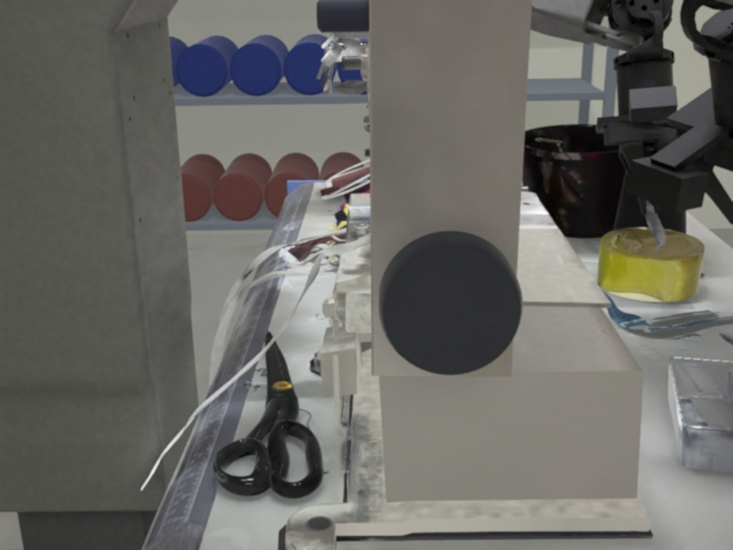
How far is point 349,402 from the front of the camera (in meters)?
0.68

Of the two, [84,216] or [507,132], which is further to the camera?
[84,216]

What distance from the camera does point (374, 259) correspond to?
0.48 meters

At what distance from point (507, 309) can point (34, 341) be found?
39.3 centimetres

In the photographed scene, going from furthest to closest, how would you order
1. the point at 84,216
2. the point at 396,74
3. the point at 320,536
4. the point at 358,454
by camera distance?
the point at 84,216 > the point at 358,454 > the point at 320,536 > the point at 396,74

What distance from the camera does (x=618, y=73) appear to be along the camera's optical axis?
0.93 m

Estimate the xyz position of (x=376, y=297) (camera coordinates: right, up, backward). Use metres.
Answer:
(0.005, -0.013, -0.489)

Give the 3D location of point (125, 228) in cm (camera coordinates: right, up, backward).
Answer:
(-17.6, 3.4, -64.3)

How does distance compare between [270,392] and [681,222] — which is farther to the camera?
[681,222]

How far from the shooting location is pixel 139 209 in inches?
26.17

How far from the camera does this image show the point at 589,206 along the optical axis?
3.434 feet

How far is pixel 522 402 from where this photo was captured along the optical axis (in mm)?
512

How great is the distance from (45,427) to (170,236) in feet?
0.61

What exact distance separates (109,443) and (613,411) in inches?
16.08

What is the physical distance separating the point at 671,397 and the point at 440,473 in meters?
0.23

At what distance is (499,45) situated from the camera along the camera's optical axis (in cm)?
44.2

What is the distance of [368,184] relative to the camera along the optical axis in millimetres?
1257
